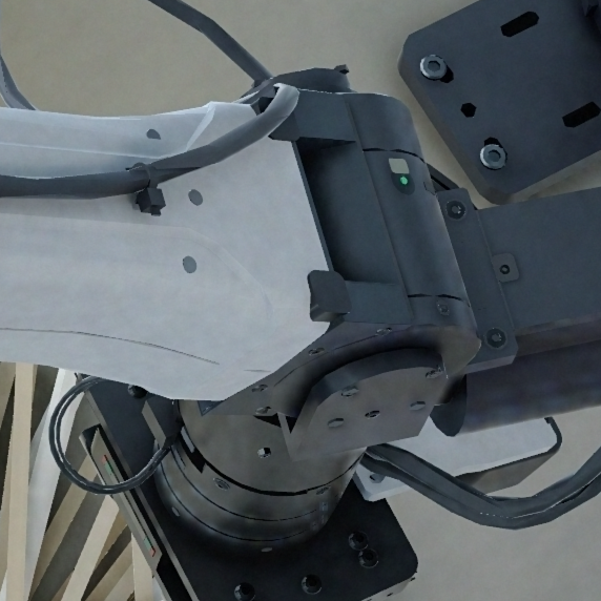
From the camera, how far is the point at (438, 19) (inches)? Approx. 51.0in.
Find the depth of the point at (474, 553). I need it in inches. Approx. 47.9in.
How much more remote from the camera is the point at (227, 519) than the point at (286, 173) (inches)? Approx. 5.8in.
Depth reading at the point at (322, 523) (inches)? Approx. 41.6in.
